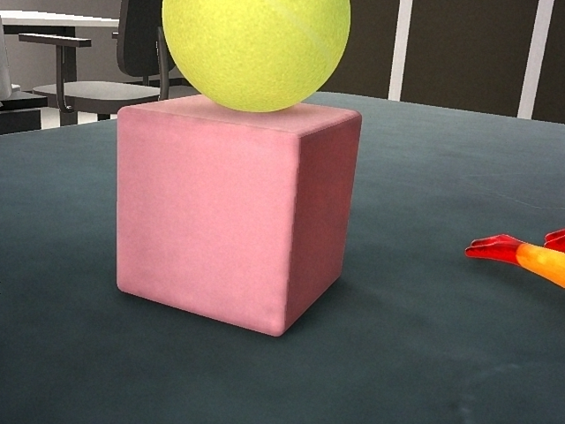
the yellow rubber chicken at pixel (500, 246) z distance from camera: 272 millimeters
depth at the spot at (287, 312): 211 millimeters
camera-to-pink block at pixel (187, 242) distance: 217 millimeters
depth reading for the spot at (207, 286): 217 millimeters
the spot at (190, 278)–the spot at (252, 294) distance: 25 millimeters
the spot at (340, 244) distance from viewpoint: 253 millimeters
